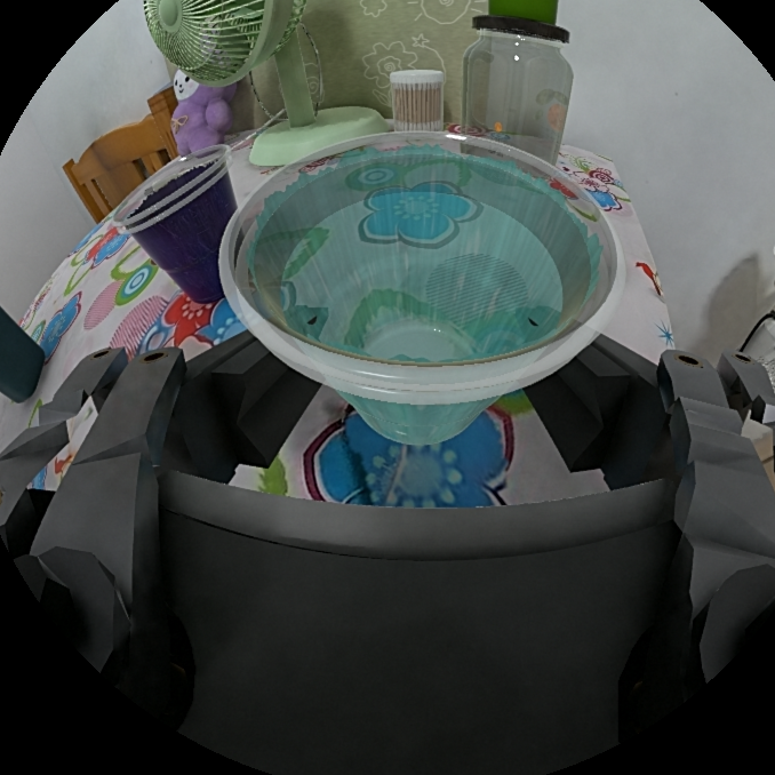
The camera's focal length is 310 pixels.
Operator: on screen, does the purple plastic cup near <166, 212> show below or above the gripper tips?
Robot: above
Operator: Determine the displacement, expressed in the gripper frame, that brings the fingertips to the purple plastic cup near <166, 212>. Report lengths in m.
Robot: left: 0.11, up: 0.05, forward: 0.01
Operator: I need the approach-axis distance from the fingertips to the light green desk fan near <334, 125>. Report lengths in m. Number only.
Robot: 0.24
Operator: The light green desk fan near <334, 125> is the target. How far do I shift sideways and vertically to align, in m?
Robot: left: 0.10, up: 0.17
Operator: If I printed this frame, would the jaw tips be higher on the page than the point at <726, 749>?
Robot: yes
